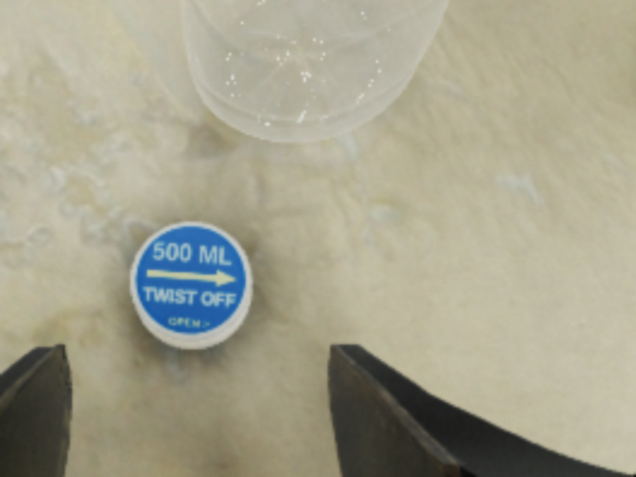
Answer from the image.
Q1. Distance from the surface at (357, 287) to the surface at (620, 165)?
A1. Best guess: 0.077 m.

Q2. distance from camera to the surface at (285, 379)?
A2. It's roughly 0.197 m from the lens.

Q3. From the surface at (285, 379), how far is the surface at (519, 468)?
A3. It comes to 0.116 m.

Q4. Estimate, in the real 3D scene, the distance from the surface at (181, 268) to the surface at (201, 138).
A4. approx 0.042 m

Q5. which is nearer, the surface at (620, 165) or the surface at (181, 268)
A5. That would be the surface at (181, 268).

